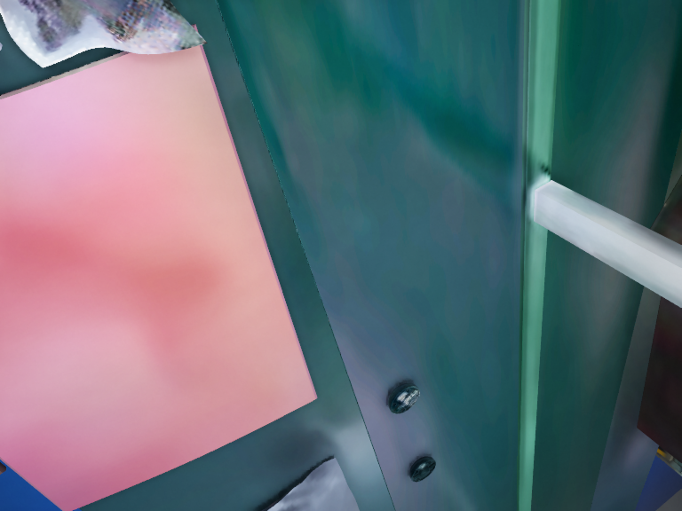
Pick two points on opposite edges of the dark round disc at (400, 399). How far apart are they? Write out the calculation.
Real size ≈ 6.9 cm
Opposite edges: (390, 410), (415, 385)
Apparent size = √((415 − 390)² + (410 − 385)²) = 35 px
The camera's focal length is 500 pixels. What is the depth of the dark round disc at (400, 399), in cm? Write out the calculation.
Depth = focal length × real size / apparent size = 500 × 6.9 / 35 = 98.6 cm
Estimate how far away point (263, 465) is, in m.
0.87
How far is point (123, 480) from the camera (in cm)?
71.9
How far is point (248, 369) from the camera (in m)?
0.73
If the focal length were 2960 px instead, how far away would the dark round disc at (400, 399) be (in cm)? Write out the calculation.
Depth = focal length × real size / apparent size = 2960 × 6.9 / 35 = 583.5 cm
